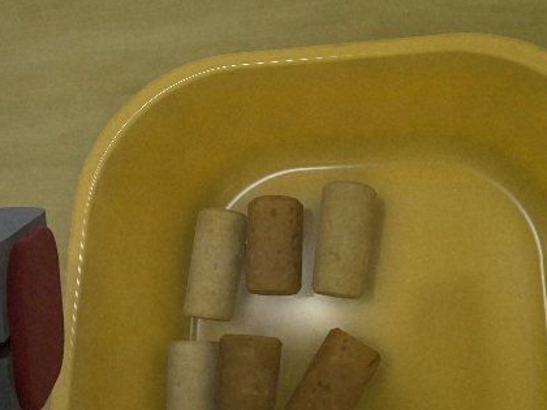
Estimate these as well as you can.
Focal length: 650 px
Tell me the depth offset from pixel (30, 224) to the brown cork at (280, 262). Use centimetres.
Along the optical axis, the brown cork at (280, 262) is offset behind pixel (30, 224) by 10.4 centimeters.
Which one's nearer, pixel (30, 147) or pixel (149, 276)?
Checking pixel (30, 147) against pixel (149, 276), the one with less depth is pixel (149, 276).
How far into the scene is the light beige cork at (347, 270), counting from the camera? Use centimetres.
By my estimate, the light beige cork at (347, 270) is 22.4 centimeters from the camera.
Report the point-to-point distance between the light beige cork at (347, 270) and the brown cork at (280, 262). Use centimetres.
The distance separating the light beige cork at (347, 270) and the brown cork at (280, 262) is roughly 2.4 centimeters.
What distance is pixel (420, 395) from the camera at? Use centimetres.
The distance between the lens and pixel (420, 395) is 22.5 centimeters.
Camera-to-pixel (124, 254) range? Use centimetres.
Measured from the camera, pixel (124, 254) is 22.1 centimeters away.
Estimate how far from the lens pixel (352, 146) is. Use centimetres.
Pixel (352, 146) is at a depth of 25.0 centimeters.
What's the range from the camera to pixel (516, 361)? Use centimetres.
The depth at pixel (516, 361) is 22.0 centimeters.
